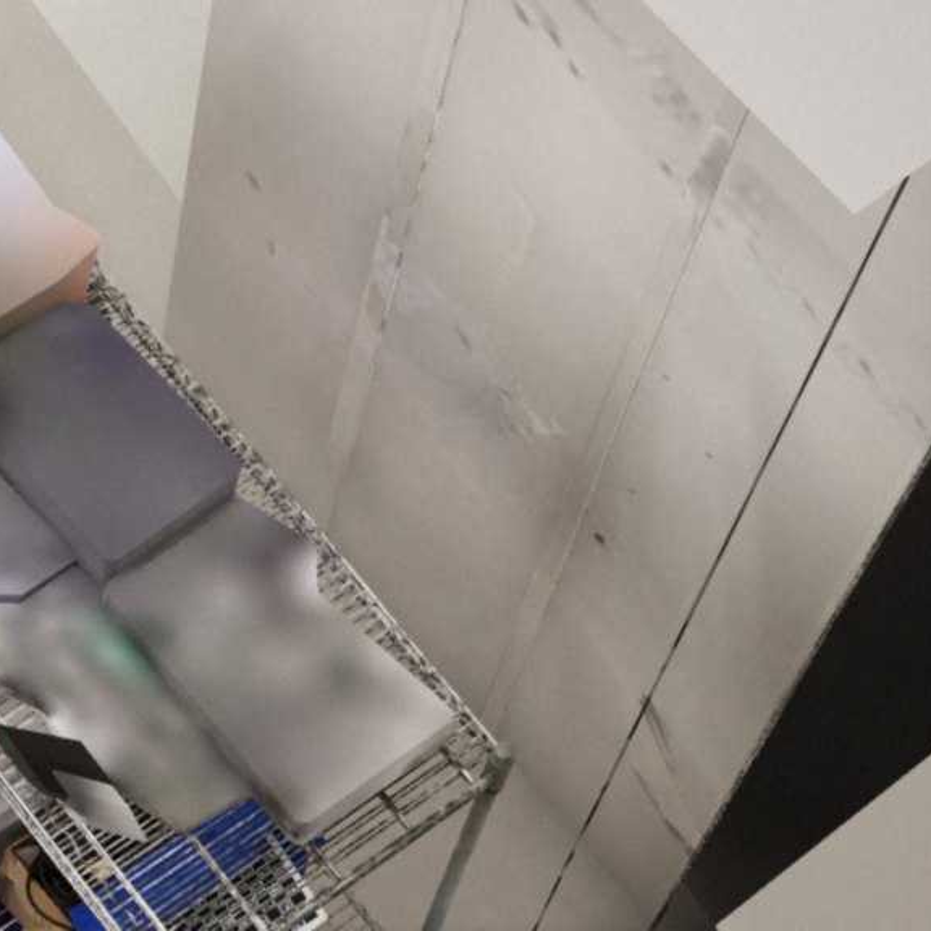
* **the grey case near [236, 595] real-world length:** 0.41 m.
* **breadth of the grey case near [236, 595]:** 0.23 m.
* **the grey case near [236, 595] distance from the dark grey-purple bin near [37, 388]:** 0.36 m.
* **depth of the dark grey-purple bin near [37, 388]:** 4.45 m.
